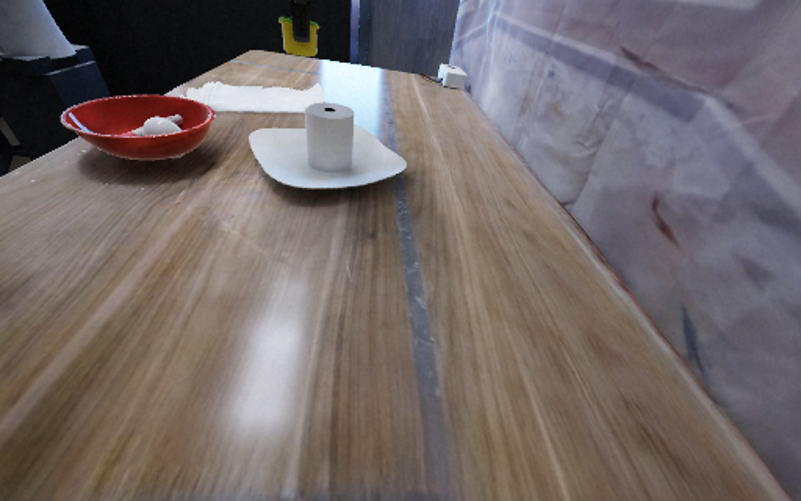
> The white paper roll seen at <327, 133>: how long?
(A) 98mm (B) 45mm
(A)
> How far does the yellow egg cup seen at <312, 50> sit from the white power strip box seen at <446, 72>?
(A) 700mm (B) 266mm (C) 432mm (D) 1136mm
(A)
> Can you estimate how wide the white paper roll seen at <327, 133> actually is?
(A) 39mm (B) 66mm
(B)
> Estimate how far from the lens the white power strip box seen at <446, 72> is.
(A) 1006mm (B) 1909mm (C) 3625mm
(A)
